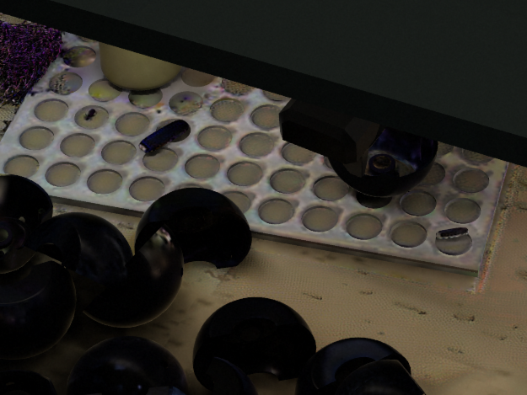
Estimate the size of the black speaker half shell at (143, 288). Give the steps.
Actual span ~ 7.3 cm
Edges: (110, 325), (181, 248)
Span in pixels = sqrt((181 - 110)**2 + (325 - 248)**2) = 105 px
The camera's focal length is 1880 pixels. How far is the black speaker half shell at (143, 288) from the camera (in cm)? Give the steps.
Depth = focal length * actual span / span in pixels = 1880 * 7.3 / 105 = 130.7 cm
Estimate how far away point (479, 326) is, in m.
1.337
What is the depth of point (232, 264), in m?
1.381
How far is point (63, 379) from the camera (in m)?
1.310
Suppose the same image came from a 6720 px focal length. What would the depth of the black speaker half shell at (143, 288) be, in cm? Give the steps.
Depth = focal length * actual span / span in pixels = 6720 * 7.3 / 105 = 467.2 cm
